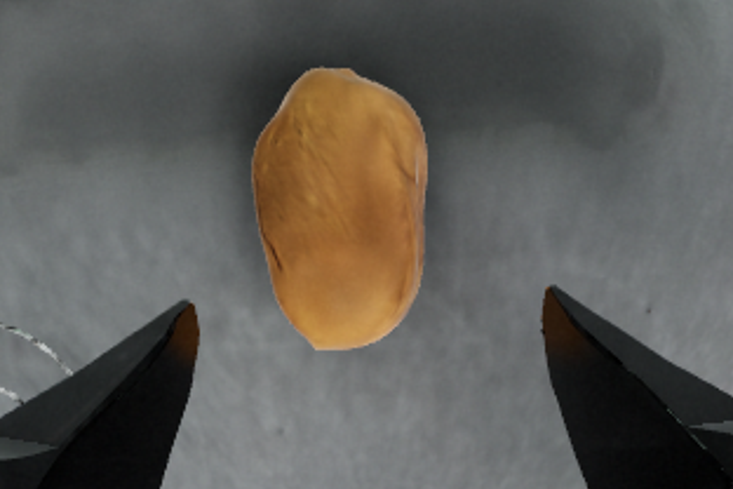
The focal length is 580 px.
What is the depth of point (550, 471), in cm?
22.0
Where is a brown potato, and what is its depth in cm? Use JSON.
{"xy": [327, 245], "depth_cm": 17.2}
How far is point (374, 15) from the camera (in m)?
0.21
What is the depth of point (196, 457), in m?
0.22
